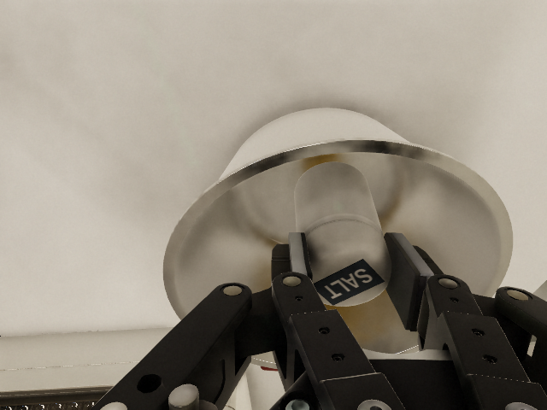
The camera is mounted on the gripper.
The toy shaker at pixel (335, 201) lies at roughly 0.17m from the camera.
Measured in 3D, the distance from point (462, 81) to the toy shaker at pixel (335, 201) is 0.10m.
Point (70, 351) lies at roughly 0.32m from the camera.
The depth of point (253, 102) is 0.21m.
Comparing how far point (462, 81) and point (394, 191) are from the camera, the nearer is point (462, 81).
The 3D distance between point (70, 351) and point (253, 102) comes to 0.25m.
Point (244, 243) and point (226, 193) are 0.04m apart.
